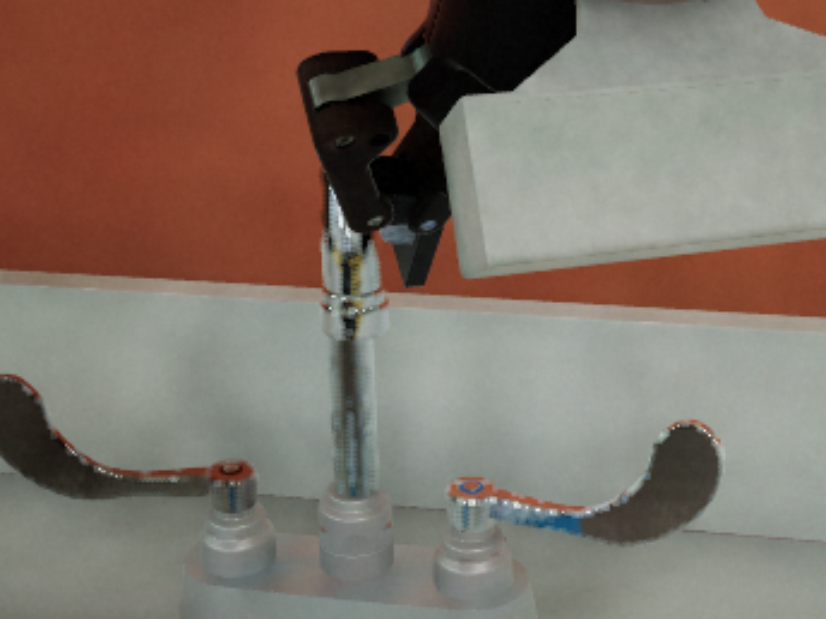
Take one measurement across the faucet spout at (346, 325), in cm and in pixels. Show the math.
Physical span ≈ 2.2 cm
Opposite edges: (321, 326), (388, 325)
Span in the image = √((388 - 321)² + (326 - 325)²) = 67 px
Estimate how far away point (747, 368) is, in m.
0.721
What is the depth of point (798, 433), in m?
0.726
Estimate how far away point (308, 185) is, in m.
0.752
